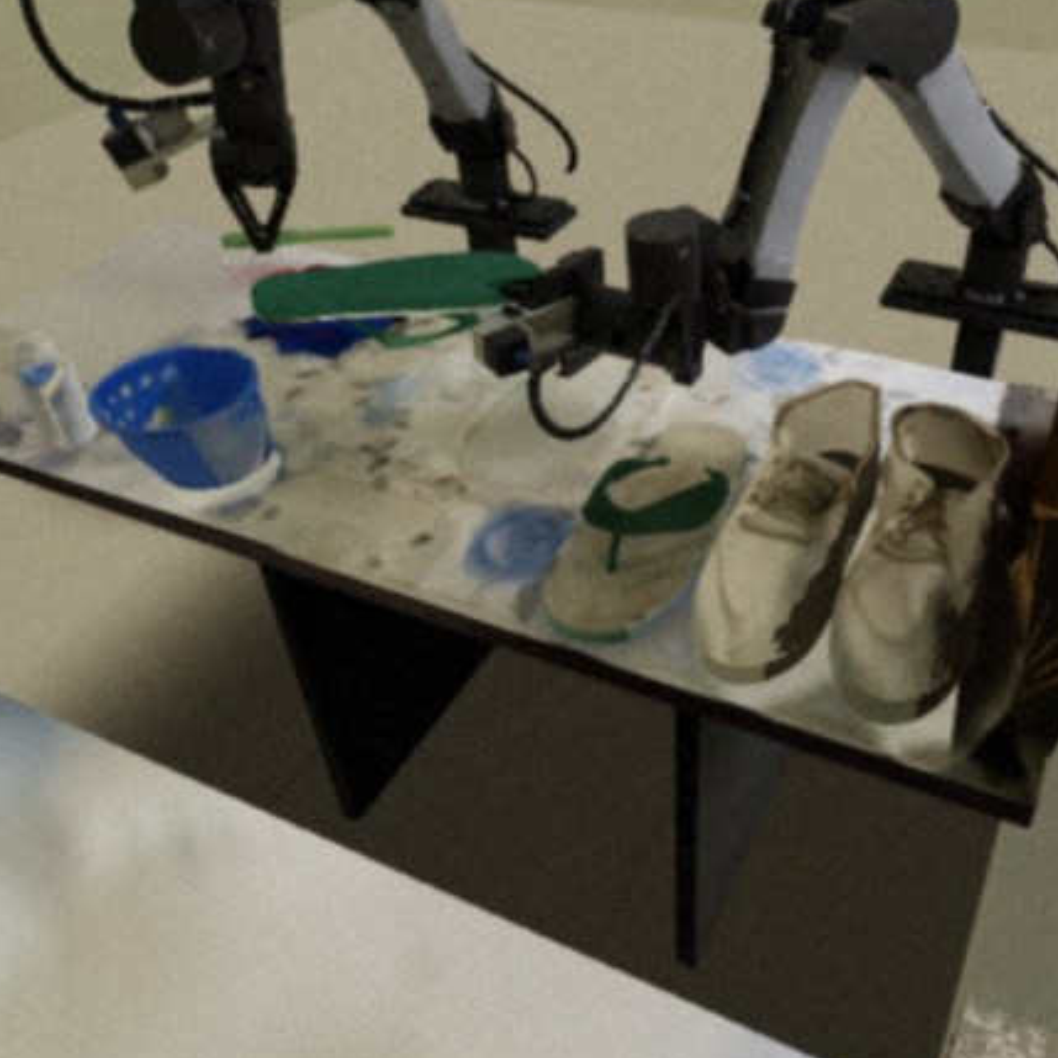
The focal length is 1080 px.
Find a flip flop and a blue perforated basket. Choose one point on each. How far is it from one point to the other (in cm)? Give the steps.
Flip flop: at (657, 531), depth ≈ 81.9 cm
Blue perforated basket: at (191, 435), depth ≈ 89.1 cm
Difference in the image plane ≈ 39.0 cm
Depth difference = 89.1 - 81.9 = 7.2 cm
Distance = sqrt(difference in the image plane^2 + depth difference^2) = sqrt(39.0^2 + 7.2^2) = 39.7 cm
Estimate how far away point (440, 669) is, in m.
1.28
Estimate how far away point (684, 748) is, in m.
0.85
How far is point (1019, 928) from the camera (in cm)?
81.1
